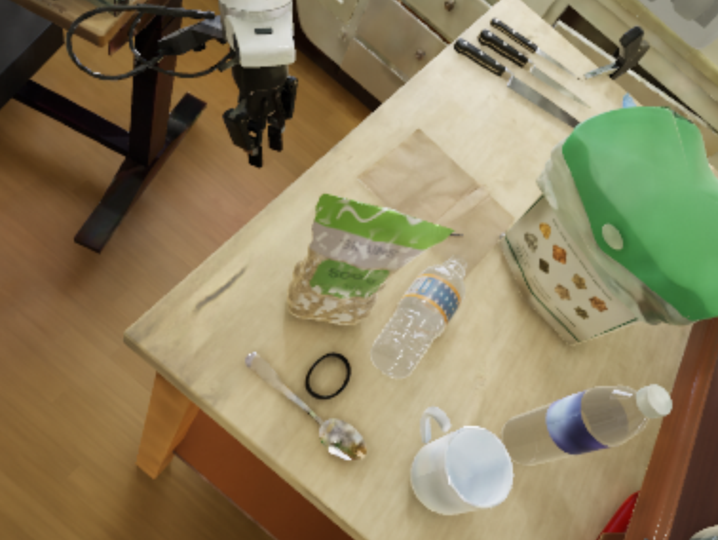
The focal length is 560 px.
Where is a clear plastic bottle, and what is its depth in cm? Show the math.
Position in the image: (409, 326)
Edges: (400, 300), (444, 329)
Apparent size = sqrt((444 - 400)**2 + (329 - 300)**2) = 53 px
Actual size ~ 6.3 cm
Depth = focal length * actual size / apparent size = 560 * 6.3 / 53 = 66.6 cm
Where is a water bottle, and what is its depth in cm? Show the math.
Position in the image: (582, 428)
Edges: (579, 391), (594, 450)
Apparent size = sqrt((594 - 579)**2 + (450 - 391)**2) = 61 px
Actual size ~ 6.1 cm
Depth = focal length * actual size / apparent size = 560 * 6.1 / 61 = 56.0 cm
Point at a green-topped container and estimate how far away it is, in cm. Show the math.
Position in the image: (671, 240)
Edges: (555, 144), (697, 321)
Apparent size = sqrt((697 - 555)**2 + (321 - 144)**2) = 227 px
Actual size ~ 25.9 cm
Depth = focal length * actual size / apparent size = 560 * 25.9 / 227 = 63.9 cm
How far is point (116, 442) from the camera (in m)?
1.366
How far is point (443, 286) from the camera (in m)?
0.683
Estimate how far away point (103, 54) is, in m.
1.825
